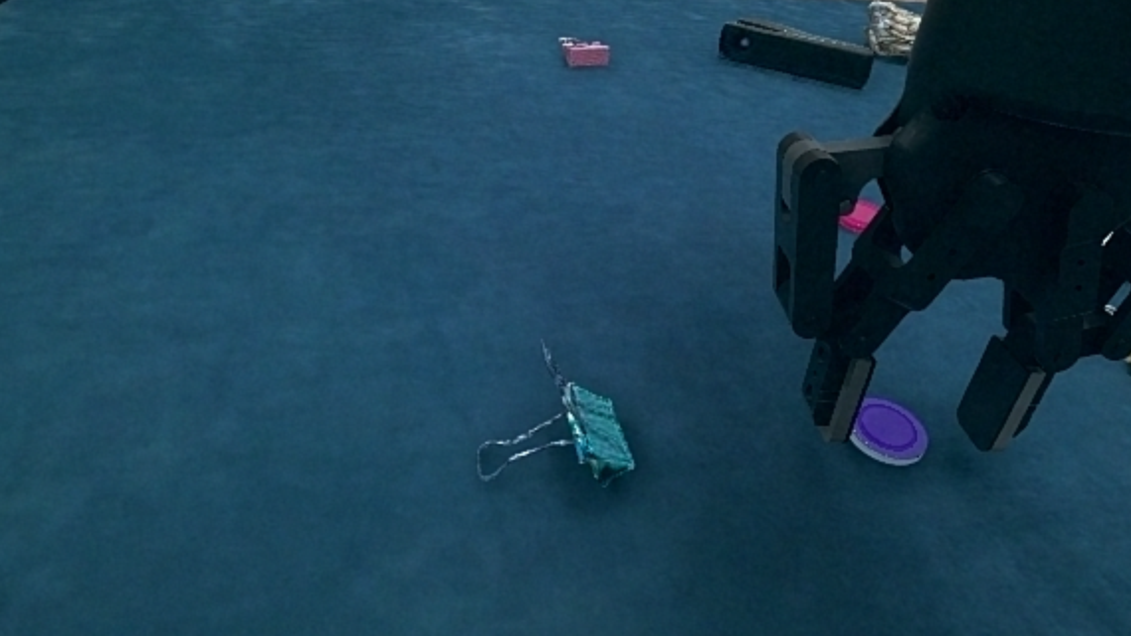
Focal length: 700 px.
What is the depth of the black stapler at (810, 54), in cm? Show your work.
True span ≈ 12.3 cm
Opposite edges: (721, 34), (871, 68)
Span in pixels = sqrt((871 - 721)^2 + (68 - 34)^2) = 154 px
Depth = focal length * true span / span in pixels = 700 * 12.3 / 154 = 55.9 cm
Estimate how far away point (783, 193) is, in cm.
21.1
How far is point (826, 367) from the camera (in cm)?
23.2
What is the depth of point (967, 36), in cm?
17.5
